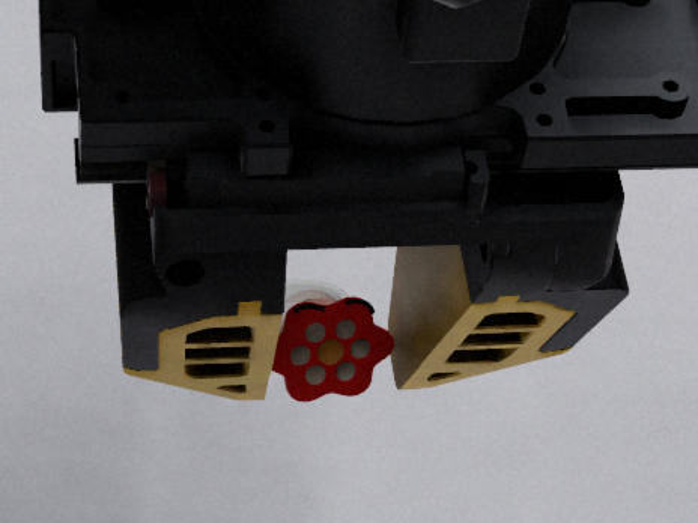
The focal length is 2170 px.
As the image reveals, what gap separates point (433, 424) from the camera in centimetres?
50.1

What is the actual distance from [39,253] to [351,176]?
0.26 meters

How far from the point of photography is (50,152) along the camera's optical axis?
597 mm

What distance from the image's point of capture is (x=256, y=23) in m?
0.30

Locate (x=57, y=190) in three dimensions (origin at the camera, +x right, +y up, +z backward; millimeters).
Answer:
(-78, 19, -581)

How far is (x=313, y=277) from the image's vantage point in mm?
549

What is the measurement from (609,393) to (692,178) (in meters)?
0.10

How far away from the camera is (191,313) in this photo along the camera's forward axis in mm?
336

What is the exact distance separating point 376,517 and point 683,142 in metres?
0.18

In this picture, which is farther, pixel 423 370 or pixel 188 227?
pixel 423 370

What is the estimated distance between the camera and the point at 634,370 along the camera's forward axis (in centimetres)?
51.9

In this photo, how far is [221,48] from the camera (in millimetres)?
314

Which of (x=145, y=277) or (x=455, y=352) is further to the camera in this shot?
(x=455, y=352)

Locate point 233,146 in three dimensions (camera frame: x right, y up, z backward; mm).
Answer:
(-16, 16, -309)

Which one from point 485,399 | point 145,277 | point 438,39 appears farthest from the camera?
point 485,399

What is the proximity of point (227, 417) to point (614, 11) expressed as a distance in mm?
197

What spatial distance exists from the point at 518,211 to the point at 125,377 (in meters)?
0.21

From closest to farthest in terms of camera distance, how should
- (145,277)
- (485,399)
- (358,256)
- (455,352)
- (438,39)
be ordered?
(438,39)
(145,277)
(455,352)
(485,399)
(358,256)

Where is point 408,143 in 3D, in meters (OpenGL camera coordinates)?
(0.009, 0.017, -0.312)

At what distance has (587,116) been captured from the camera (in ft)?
1.04

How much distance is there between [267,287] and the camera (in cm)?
33.4

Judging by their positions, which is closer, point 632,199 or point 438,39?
point 438,39

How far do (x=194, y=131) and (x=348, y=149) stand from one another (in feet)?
0.07
